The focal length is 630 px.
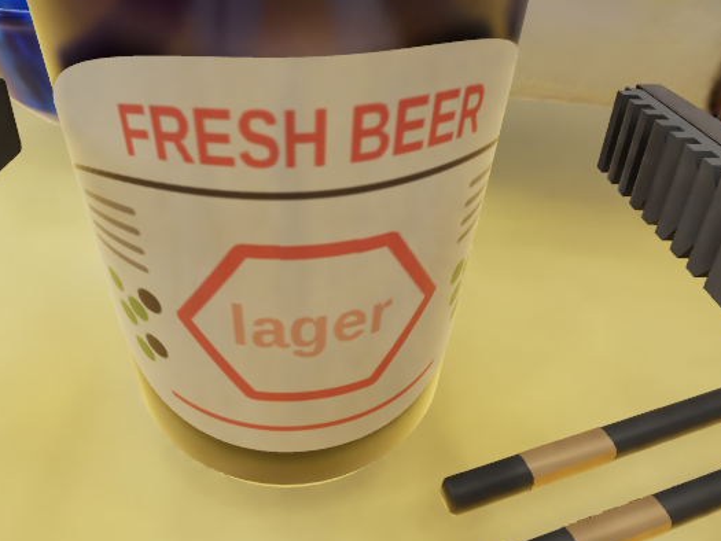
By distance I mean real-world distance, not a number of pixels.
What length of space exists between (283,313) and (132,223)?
25 millimetres

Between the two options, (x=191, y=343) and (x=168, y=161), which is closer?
(x=168, y=161)

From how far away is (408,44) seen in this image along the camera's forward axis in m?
0.07

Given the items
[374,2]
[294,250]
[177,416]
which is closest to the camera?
[374,2]

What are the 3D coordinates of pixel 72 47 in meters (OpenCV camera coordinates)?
(-0.035, -0.027, 0.072)

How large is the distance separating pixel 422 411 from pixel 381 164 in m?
0.08

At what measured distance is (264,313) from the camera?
0.304ft

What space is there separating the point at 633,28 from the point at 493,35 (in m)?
0.14

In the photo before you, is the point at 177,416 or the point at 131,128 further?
the point at 177,416

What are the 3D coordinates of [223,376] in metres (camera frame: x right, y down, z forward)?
(-0.023, 0.018, 0.105)

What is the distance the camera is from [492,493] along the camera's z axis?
0.437 feet

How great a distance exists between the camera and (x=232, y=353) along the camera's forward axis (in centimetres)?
10.0

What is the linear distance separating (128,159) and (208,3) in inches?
1.02

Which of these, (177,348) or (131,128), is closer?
(131,128)

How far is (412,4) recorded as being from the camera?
66mm

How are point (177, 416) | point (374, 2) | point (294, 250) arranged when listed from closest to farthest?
point (374, 2) → point (294, 250) → point (177, 416)

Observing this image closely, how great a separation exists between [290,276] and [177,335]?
0.03 meters

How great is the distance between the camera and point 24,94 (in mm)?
216

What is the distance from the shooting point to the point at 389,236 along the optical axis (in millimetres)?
88

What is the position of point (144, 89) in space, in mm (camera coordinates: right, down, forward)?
(-25, -21, 70)

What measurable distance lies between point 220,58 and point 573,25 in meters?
0.16

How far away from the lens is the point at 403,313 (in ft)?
0.34

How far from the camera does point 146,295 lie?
98 millimetres
